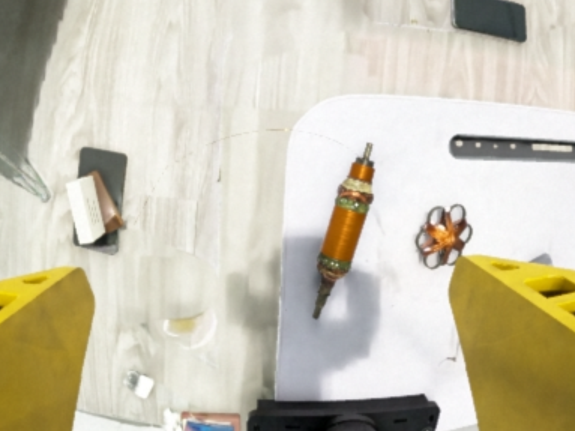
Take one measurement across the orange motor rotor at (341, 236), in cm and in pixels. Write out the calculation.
Physical size ≈ 16.1 cm
Endpoints: (314, 318), (372, 143)
Size in pixels = √((372 - 314)² + (318 - 143)²) = 184 px
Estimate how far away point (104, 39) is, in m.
0.583
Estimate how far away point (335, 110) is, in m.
0.347
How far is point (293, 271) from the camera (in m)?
0.359
